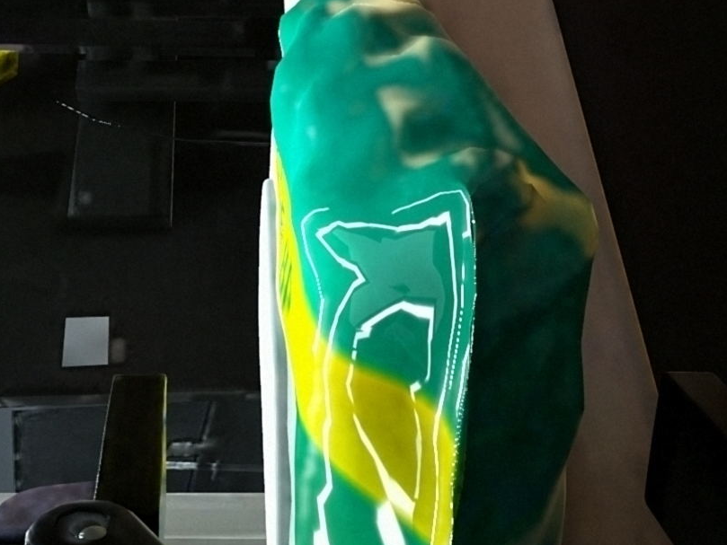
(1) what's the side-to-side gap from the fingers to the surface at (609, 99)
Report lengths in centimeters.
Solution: 8.0 centimeters right
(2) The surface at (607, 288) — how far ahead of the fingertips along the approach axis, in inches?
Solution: approximately 2.8 inches
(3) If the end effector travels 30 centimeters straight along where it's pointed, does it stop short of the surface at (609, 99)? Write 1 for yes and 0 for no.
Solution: 0
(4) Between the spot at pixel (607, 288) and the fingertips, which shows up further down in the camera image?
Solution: the fingertips
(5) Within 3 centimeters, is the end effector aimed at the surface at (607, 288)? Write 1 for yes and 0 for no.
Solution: 0
